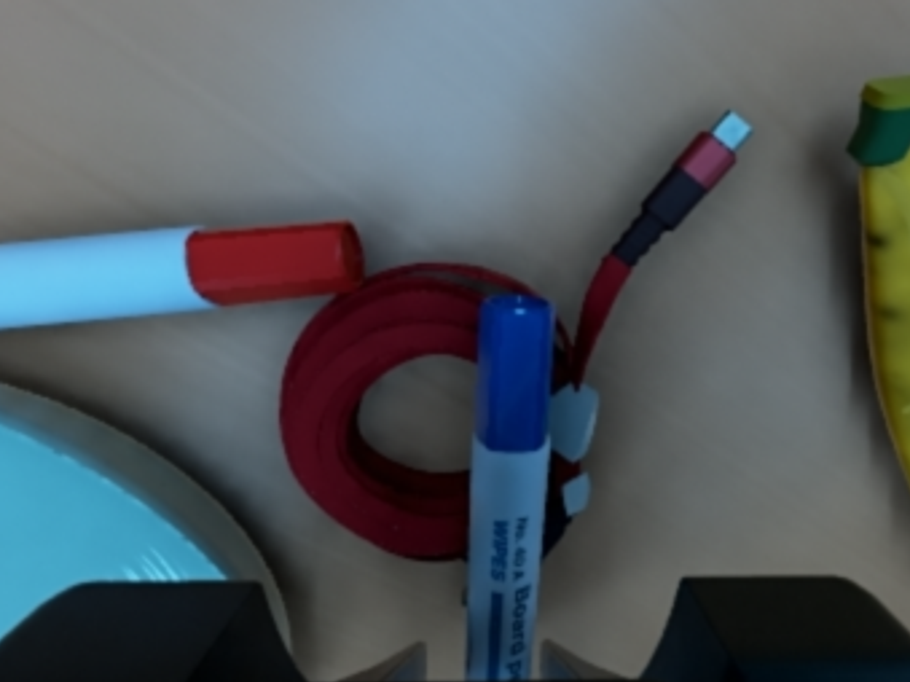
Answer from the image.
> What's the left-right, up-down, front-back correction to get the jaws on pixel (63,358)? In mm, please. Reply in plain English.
Relative to the jaws and in their own frame, pixel (63,358) is 109 mm to the left, 92 mm up and 11 mm forward.
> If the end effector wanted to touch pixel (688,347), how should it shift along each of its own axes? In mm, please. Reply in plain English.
Expressed in the hand's own frame, the displacement to pixel (688,347) is 56 mm to the right, 94 mm up and 8 mm forward.
